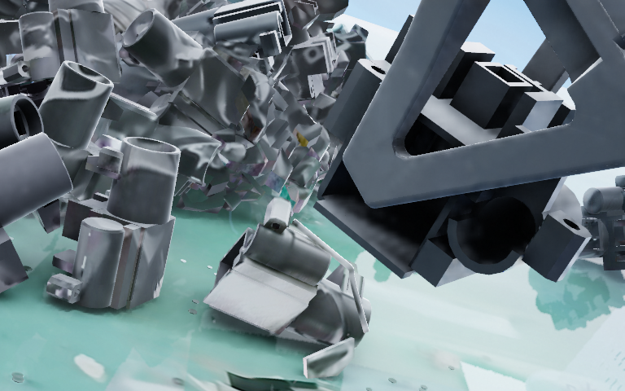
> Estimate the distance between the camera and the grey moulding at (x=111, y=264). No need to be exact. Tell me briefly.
It's 0.46m away.
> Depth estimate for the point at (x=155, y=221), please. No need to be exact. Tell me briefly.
That's 0.47m.
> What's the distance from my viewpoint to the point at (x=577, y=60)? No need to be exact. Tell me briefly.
Approximately 0.22m.
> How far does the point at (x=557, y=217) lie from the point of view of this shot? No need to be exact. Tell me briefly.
0.24m or so.
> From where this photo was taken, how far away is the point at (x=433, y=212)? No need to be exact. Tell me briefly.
Close to 0.29m.
